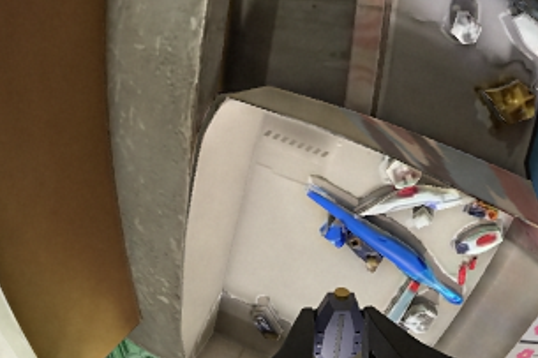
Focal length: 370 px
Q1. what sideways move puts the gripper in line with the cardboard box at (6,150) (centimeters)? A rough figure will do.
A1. 15 cm to the left.

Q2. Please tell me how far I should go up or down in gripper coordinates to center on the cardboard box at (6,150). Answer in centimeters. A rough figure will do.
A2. 5 cm up.

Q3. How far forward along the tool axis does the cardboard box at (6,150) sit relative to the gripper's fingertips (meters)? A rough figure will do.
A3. Around 0.04 m.

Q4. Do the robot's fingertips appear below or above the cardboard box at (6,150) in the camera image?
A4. Below.

